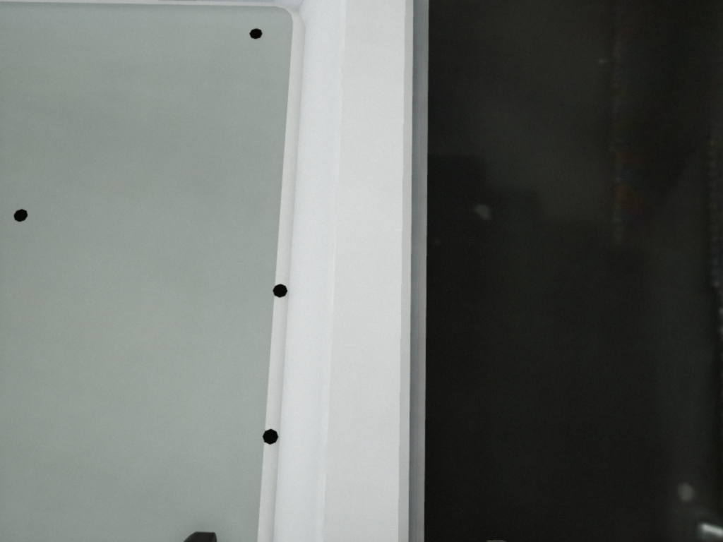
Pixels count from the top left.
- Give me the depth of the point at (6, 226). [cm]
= 15.5
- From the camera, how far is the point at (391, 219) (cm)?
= 13.2
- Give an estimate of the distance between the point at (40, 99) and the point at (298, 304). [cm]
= 6.9
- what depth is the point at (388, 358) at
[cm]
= 12.4
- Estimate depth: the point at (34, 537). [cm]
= 13.5
